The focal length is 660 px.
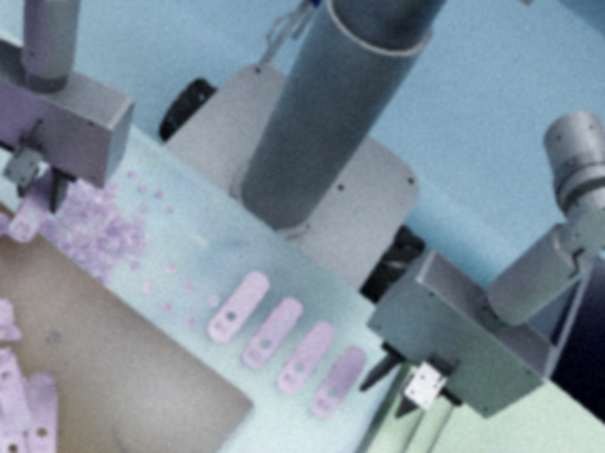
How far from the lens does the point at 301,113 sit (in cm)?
98.4

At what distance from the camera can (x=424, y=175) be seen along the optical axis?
1.841 meters

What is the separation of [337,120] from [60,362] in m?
0.526

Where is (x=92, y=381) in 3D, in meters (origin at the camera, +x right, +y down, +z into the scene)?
(-0.212, 0.163, 0.647)

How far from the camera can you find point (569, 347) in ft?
4.360

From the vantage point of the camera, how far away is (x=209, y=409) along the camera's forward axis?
674 millimetres

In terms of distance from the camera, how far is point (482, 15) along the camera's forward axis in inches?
87.48

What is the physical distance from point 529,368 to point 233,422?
1.021 ft

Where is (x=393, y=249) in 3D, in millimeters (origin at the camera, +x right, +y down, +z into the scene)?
(213, 55, 1550)

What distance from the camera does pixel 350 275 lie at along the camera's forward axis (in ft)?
4.306

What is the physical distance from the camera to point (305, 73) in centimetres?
92.8

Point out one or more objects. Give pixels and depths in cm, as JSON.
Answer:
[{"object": "pink button", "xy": [92, 207], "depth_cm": 72.7}]

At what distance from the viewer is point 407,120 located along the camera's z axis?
6.255 ft
